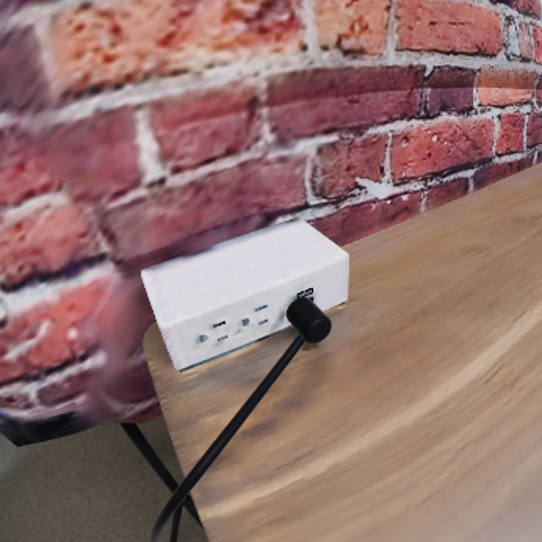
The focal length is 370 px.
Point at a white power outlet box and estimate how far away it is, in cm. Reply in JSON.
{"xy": [196, 331], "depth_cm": 23.3}
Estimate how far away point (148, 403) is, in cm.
36.7
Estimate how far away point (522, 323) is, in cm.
21.8
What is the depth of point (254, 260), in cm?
26.3
